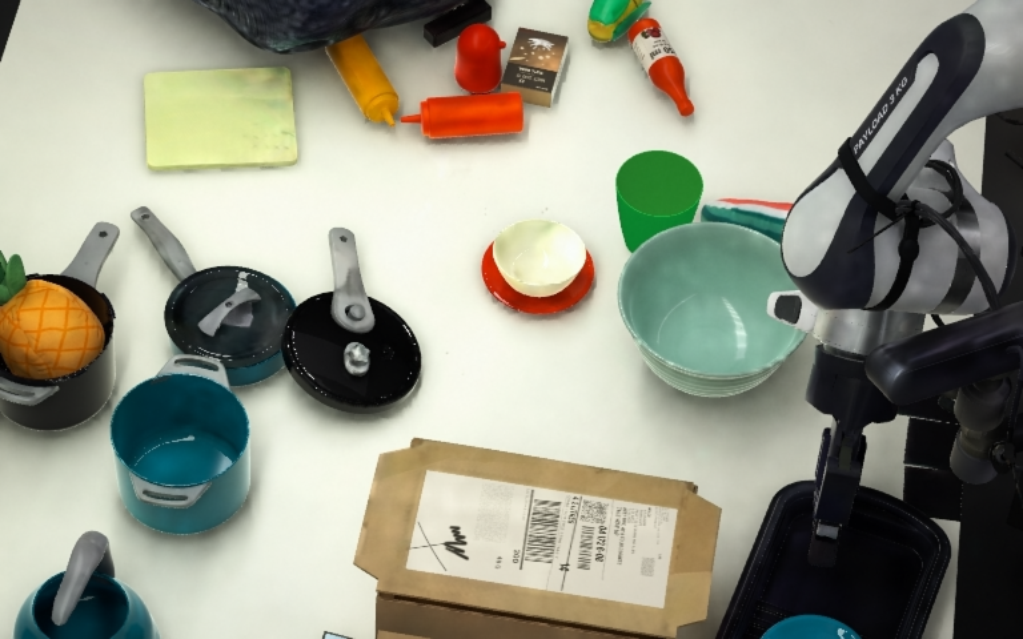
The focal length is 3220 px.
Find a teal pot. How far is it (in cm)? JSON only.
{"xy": [208, 467], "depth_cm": 270.5}
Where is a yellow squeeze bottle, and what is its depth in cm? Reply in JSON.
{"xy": [381, 96], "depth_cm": 293.0}
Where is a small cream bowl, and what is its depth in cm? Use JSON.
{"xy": [549, 249], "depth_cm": 285.3}
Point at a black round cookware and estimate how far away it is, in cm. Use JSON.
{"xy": [381, 349], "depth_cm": 276.0}
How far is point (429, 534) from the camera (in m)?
2.530
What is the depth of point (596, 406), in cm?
276.5
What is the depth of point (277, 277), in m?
2.838
